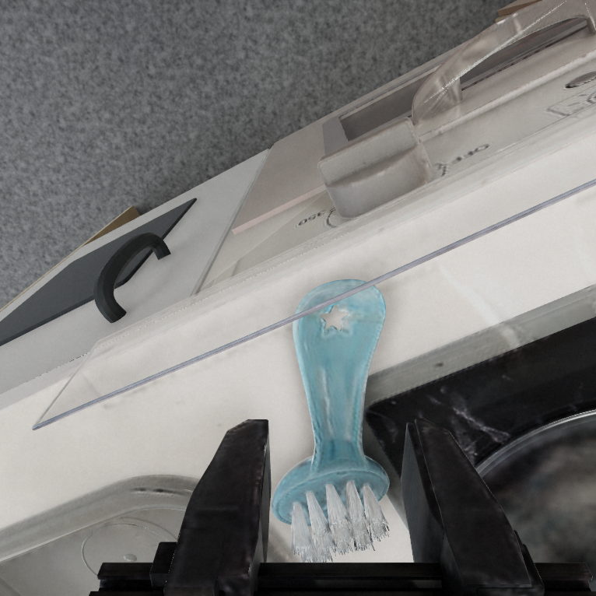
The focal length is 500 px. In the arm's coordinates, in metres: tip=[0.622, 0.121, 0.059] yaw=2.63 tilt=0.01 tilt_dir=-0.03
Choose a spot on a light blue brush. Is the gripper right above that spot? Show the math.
Light blue brush: at (314, 503)
Where the gripper would land: (332, 399)
Offset right in the image ≈ -0.006 m
Offset up in the image ≈ -0.030 m
Image right, in the arm's axes = (cos(yaw), sin(yaw)) = (cos(2.63), sin(2.63)) = (-0.872, 0.490)
Image up, in the arm's axes = (-sin(yaw), cos(yaw)) = (-0.490, -0.872)
Move = offset right × image right + offset up × image up = -0.006 × (-0.872, 0.490) + (-0.030) × (-0.490, -0.872) = (0.020, 0.023) m
Target = tip + move = (0.622, 0.121) + (0.020, 0.023) = (0.642, 0.144) m
Distance to move = √(0.020² + 0.023²) = 0.030 m
Lined up (within 0.02 m)? 0.030 ≥ 0.02, so no
